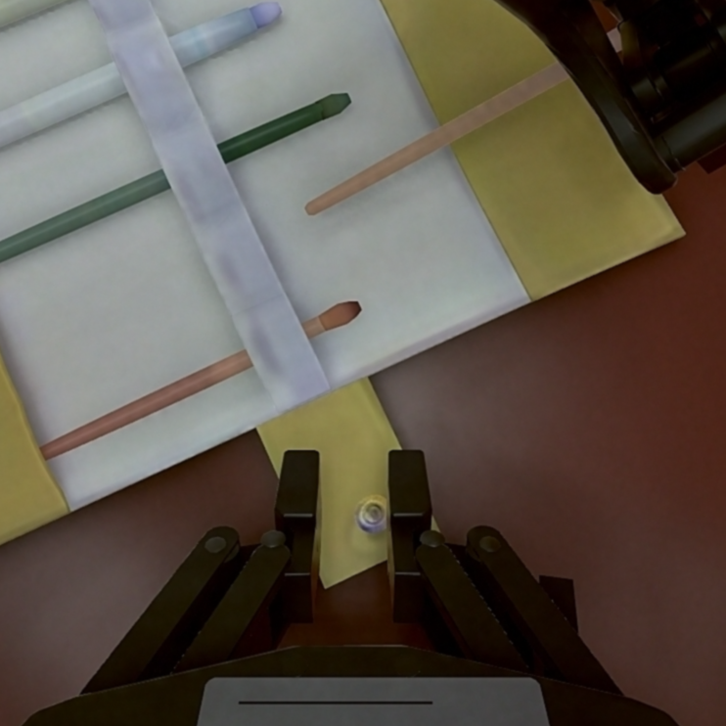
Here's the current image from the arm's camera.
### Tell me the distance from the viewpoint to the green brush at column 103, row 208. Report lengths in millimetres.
approximately 183 mm

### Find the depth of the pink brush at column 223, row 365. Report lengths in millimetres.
approximately 178 mm

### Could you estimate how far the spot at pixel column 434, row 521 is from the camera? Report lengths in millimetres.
approximately 173 mm

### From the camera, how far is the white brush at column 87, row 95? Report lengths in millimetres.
approximately 185 mm

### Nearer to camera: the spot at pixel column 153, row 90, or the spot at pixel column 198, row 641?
the spot at pixel column 198, row 641

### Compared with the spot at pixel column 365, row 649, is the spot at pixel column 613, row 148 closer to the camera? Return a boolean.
false

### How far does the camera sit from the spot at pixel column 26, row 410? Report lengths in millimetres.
approximately 179 mm

